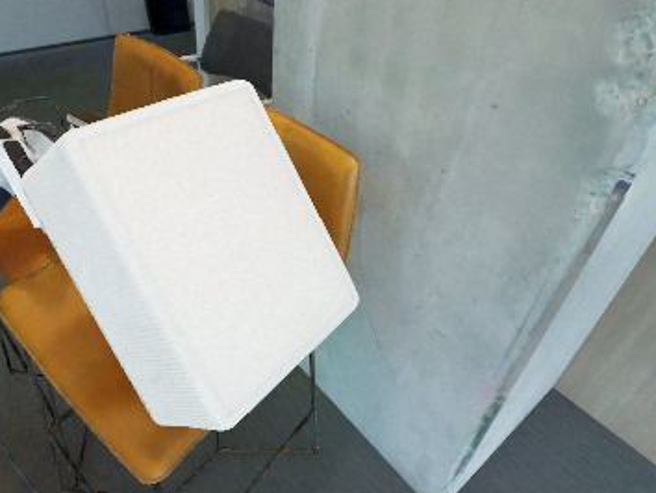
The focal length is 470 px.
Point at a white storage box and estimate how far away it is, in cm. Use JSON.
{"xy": [201, 188], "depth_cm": 55.3}
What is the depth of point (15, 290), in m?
0.814
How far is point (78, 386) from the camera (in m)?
0.720
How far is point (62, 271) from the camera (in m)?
0.855
